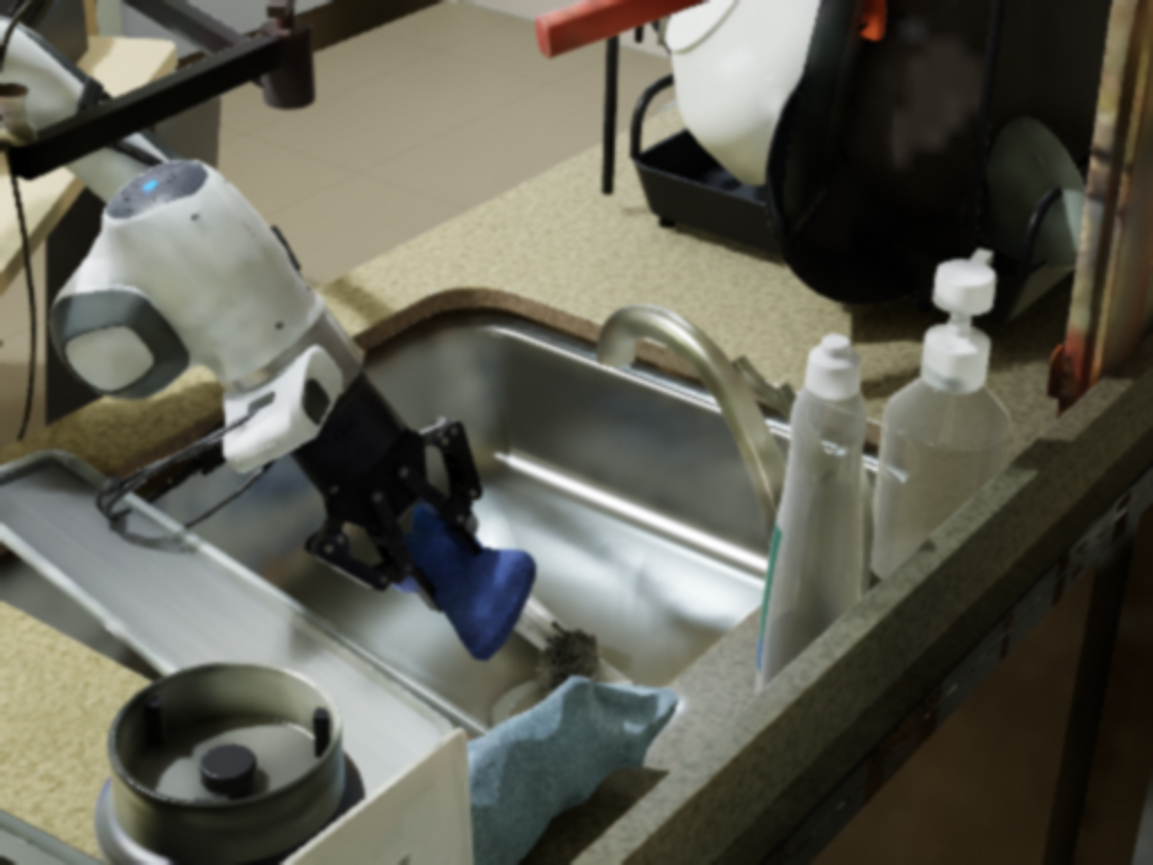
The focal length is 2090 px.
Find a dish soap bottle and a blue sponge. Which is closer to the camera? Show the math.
Dish soap bottle: at (827, 573), depth: about 114.8 cm
Blue sponge: at (462, 591), depth: about 142.8 cm
Comparison: 114.8 < 142.8
Closer to the camera: dish soap bottle
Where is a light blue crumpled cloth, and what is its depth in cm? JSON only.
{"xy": [514, 794], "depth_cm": 108.4}
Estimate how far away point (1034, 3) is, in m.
1.60
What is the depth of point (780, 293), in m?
1.71
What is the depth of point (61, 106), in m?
1.39
